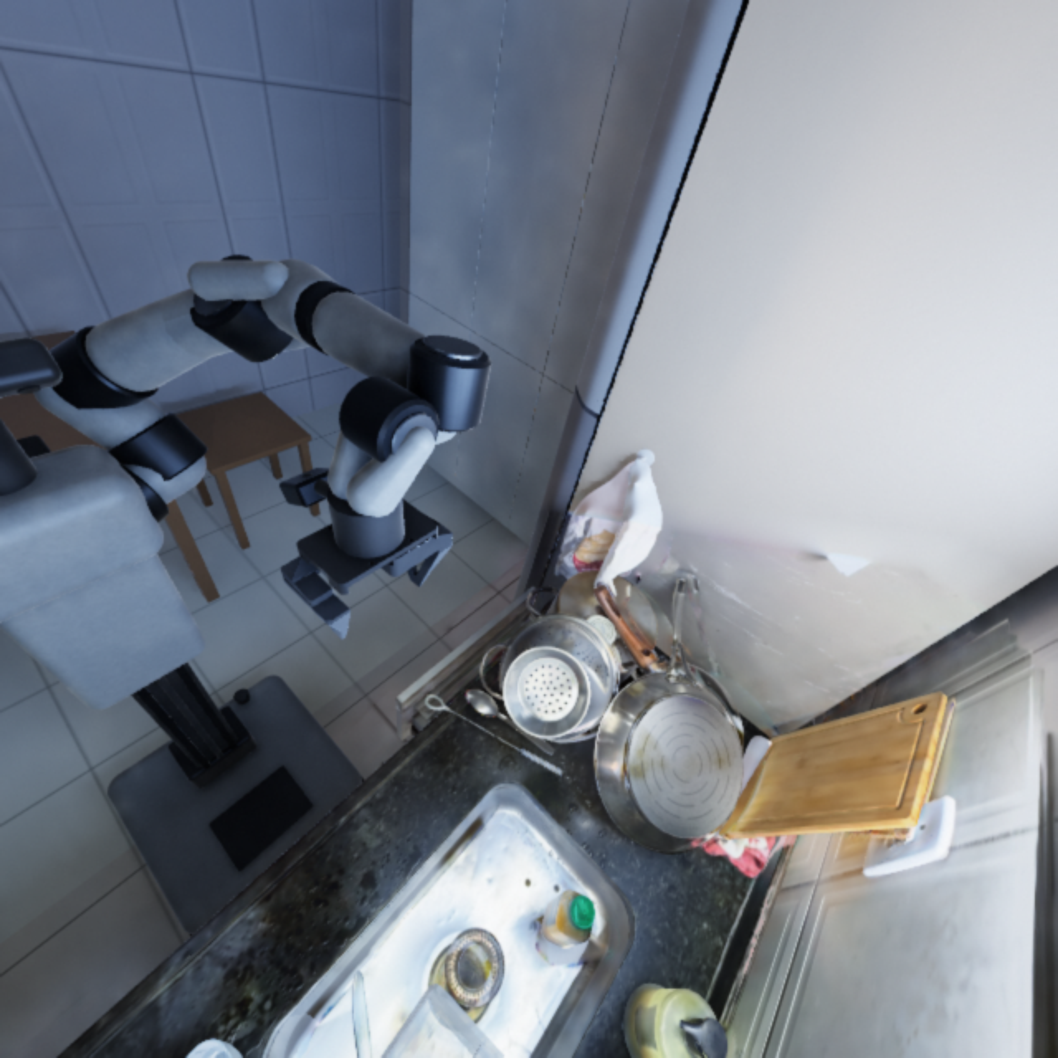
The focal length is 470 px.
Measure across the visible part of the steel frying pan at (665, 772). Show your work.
Real size ≈ 23.1 cm
Edge pixels: (595, 745), (720, 702)
Apparent size = √((720 − 595)² + (745 − 702)²) = 132 px
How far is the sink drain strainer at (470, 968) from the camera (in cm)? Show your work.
Real size ≈ 8.6 cm
Edge pixels: (445, 968), (502, 968)
Apparent size = 502 − 445 = 57 px
Distance = focal length × real size ÷ apparent size = 470 × 8.6 ÷ 57 = 70.9 cm
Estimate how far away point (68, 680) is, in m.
0.65
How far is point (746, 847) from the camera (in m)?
0.76
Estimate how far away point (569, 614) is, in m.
0.90
